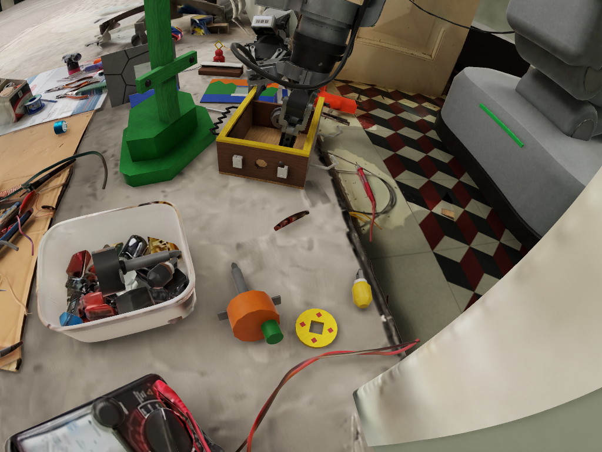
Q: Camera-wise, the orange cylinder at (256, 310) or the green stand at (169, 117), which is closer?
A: the orange cylinder
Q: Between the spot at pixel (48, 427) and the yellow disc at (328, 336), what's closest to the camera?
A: the spot at pixel (48, 427)
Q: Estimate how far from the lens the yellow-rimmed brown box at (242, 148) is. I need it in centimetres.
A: around 41.2 cm
